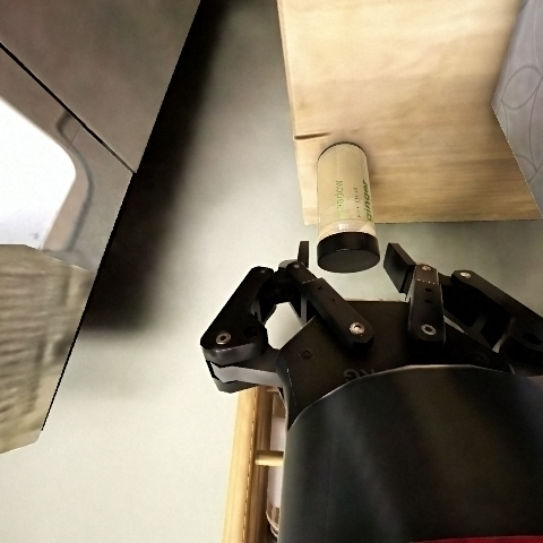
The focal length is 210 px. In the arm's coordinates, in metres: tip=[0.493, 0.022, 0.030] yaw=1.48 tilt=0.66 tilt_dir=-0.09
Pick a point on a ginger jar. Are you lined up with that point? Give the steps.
Ginger jar: at (350, 199)
Going straight down, the gripper lands at: (343, 218)
Error right in the image ≈ 0.001 m
Error up in the image ≈ 0.024 m
Image right, in the arm's axes = (cos(yaw), sin(yaw)) = (cos(1.48), sin(1.48)) = (0.091, 0.996)
Image up, in the arm's axes = (-sin(yaw), cos(yaw)) = (-0.996, 0.091)
Move = error right * image right + error up * image up = 0.001 * (0.091, 0.996) + 0.024 * (-0.996, 0.091) = (-0.024, 0.003) m
Goal = tip + move = (0.493, 0.022) + (-0.024, 0.003) = (0.469, 0.025) m
Length of the move = sqrt((-0.024)^2 + 0.003^2) = 0.024 m
Lined up (within 0.02 m)? 0.024 >= 0.02, so no
